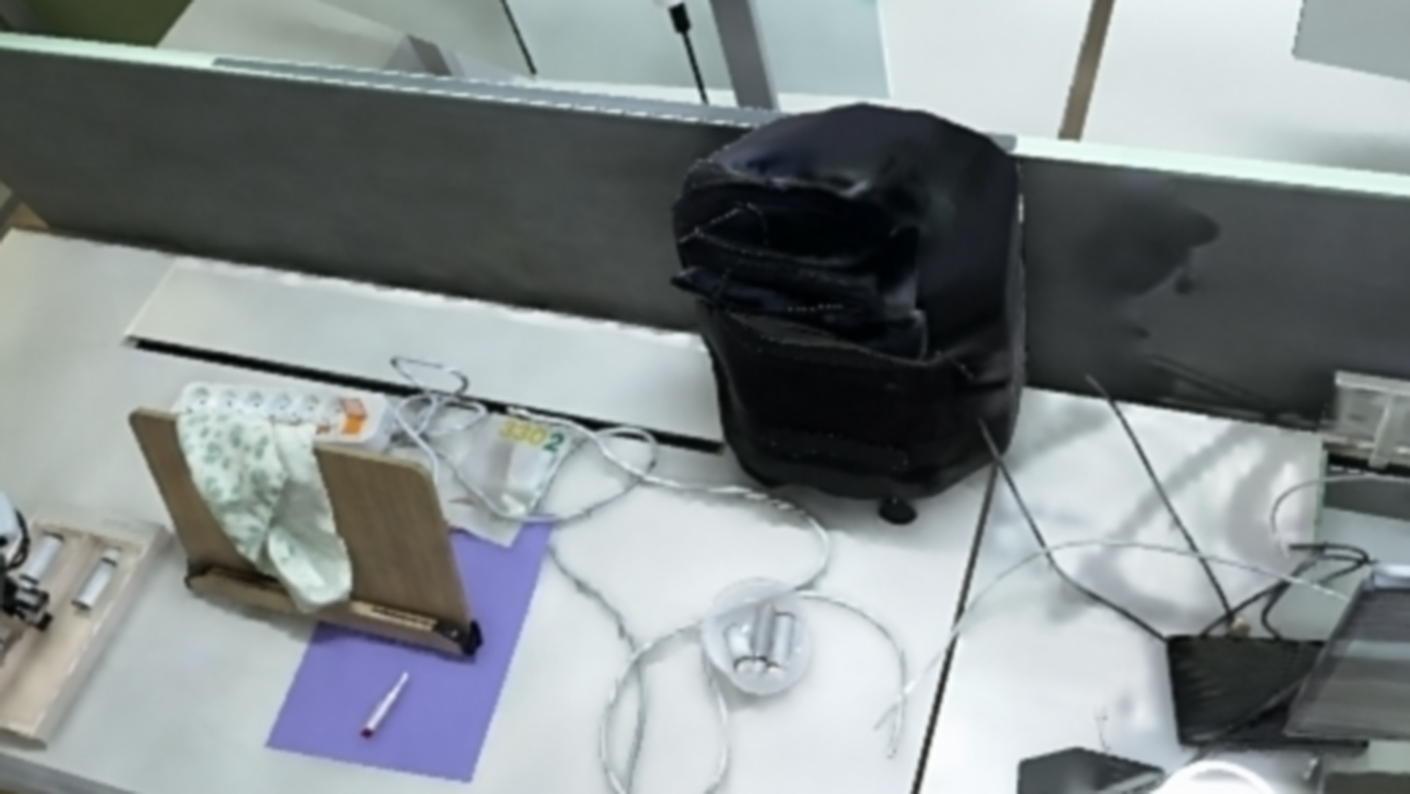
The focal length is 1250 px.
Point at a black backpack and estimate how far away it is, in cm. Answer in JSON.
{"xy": [845, 339], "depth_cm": 120.2}
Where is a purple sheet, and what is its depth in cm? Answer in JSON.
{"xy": [350, 677], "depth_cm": 145.9}
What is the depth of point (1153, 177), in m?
1.196
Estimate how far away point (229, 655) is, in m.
1.501
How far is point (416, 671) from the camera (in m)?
1.450
